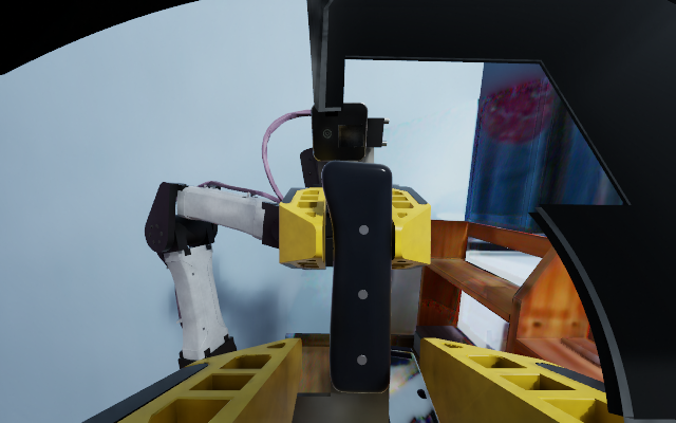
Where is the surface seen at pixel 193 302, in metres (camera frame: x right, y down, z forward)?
(-0.257, 0.163, 0.349)

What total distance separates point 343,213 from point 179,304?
0.439m

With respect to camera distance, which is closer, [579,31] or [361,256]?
[579,31]

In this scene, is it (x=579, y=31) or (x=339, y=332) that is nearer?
(x=579, y=31)

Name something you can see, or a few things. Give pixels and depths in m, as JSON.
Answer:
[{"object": "black handled knife", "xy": [365, 192], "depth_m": 0.086}]

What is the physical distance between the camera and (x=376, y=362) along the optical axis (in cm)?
8.5

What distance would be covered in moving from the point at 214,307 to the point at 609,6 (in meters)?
0.490

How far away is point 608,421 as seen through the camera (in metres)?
0.037

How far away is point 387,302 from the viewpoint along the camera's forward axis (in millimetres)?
86

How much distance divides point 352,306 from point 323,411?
5.4 centimetres

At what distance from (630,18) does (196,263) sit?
46.1 cm

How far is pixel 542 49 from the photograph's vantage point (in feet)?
0.062

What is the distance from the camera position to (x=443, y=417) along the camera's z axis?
65 millimetres

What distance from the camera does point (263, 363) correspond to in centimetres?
6.1

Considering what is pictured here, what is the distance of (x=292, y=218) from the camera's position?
0.099 metres

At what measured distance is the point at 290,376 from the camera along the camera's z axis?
66 mm

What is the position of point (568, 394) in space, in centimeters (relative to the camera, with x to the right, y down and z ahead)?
(4.7, 3.7, 4.0)

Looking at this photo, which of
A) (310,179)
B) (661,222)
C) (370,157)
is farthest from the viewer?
(310,179)
